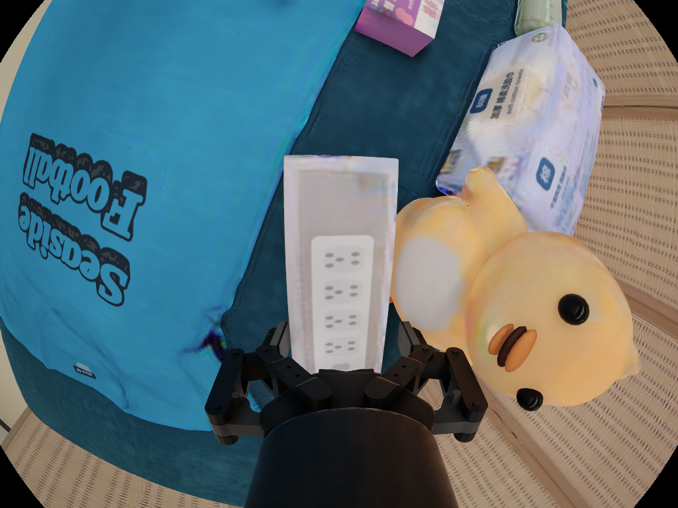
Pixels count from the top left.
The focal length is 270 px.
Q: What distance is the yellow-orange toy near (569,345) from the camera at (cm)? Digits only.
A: 7.4
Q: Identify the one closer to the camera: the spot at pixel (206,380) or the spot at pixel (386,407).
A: spot at pixel (386,407)
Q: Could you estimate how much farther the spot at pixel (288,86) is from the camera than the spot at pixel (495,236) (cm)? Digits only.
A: 5.8
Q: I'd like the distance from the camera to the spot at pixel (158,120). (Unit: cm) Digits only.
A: 18.3
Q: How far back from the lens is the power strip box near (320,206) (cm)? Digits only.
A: 17.5
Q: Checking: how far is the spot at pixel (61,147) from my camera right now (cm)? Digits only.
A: 16.0
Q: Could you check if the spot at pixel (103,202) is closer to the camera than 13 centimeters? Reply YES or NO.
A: NO
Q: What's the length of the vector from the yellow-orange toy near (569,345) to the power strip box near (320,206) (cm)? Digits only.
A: 15.9
